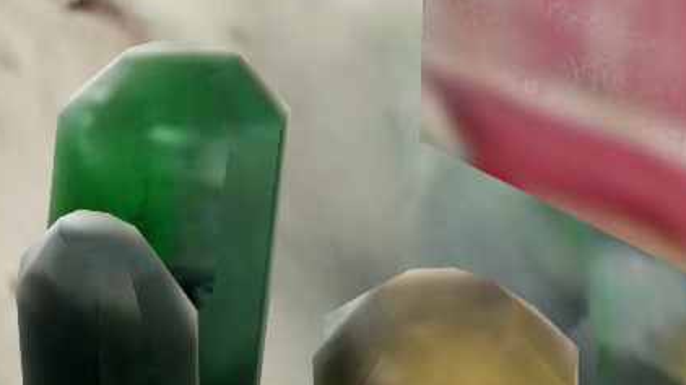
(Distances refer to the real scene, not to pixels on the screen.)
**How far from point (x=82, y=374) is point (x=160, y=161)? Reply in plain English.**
That's roughly 0.034 metres.

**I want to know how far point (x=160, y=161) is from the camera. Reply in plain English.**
It's about 0.403 metres away.

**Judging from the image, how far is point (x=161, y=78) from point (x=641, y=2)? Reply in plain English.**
It comes to 0.064 metres.

